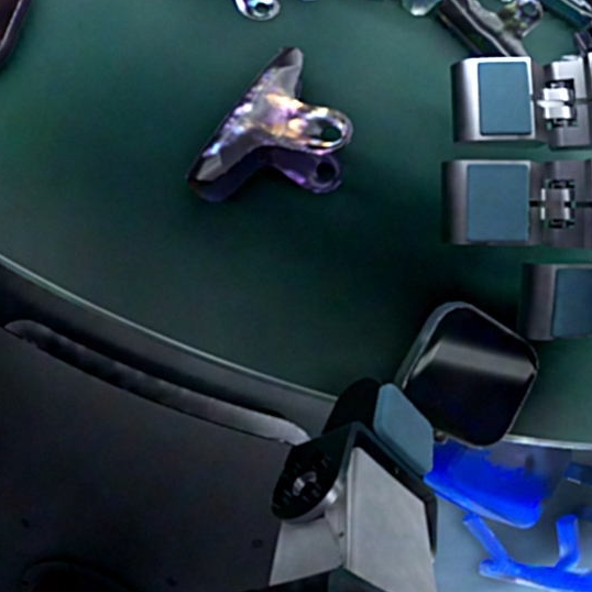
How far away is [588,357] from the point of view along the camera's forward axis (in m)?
0.14

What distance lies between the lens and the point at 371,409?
0.10 meters

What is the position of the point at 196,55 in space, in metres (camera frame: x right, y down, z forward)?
(-0.038, -0.079, 0.124)

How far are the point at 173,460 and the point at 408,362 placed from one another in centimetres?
40.8

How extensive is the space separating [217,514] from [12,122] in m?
0.45

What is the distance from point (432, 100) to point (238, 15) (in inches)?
3.25

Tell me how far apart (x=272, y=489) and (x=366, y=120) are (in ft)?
1.43

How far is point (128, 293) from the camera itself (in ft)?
0.38

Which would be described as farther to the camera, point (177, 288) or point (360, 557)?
point (177, 288)

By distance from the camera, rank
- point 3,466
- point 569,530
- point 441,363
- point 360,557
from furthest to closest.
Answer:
point 569,530 > point 3,466 > point 441,363 > point 360,557

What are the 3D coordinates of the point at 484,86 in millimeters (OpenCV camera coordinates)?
(50, -56, 93)

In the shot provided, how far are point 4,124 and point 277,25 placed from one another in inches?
4.17

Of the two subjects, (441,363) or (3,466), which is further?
(3,466)

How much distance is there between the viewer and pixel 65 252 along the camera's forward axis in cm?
11.2

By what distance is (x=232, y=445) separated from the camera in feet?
1.49

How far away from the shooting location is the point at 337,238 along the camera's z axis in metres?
0.13

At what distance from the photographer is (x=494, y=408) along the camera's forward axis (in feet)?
0.38

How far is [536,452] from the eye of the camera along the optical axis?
0.75 metres

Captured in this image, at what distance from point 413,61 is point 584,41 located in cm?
13.1

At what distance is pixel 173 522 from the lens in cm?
43.3

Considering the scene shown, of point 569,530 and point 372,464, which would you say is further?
point 569,530

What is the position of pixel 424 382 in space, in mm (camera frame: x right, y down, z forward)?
(36, 26, 114)

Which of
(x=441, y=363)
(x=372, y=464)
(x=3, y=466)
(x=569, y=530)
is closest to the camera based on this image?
(x=372, y=464)
